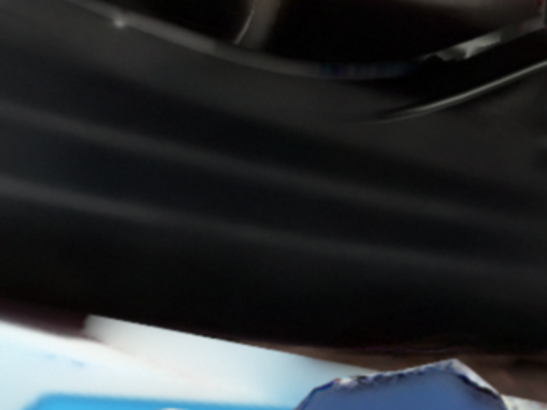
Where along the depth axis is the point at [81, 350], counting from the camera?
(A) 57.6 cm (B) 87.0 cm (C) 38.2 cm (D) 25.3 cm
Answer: A
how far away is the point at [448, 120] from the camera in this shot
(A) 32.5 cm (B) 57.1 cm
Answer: B
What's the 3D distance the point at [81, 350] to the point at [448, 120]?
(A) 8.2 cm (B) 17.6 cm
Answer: A
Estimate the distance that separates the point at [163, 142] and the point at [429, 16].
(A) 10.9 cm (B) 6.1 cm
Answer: B
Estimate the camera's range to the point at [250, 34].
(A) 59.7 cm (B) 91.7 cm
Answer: A
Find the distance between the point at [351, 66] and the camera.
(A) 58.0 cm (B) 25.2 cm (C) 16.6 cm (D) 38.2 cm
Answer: A
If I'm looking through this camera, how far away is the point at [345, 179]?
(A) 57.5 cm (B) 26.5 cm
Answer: A
